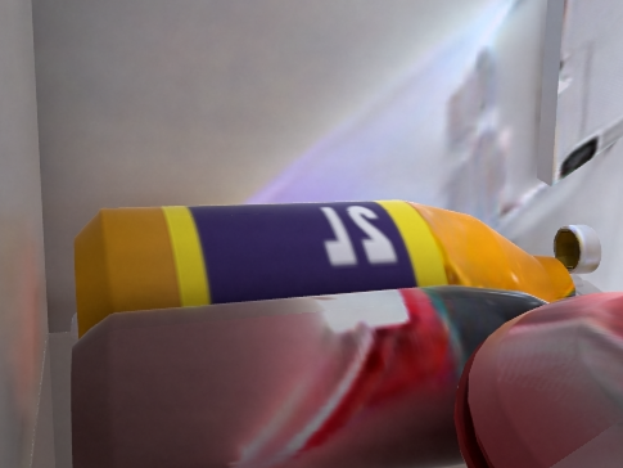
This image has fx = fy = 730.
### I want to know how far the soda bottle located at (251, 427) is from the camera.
11.0in

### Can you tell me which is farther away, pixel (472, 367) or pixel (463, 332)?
pixel (463, 332)

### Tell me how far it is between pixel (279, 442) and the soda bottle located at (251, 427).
0.5in

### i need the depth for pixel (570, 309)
10.2in

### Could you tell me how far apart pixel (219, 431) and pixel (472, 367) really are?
3.8in

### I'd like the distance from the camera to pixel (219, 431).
10.8in

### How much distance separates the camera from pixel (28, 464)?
12.7in

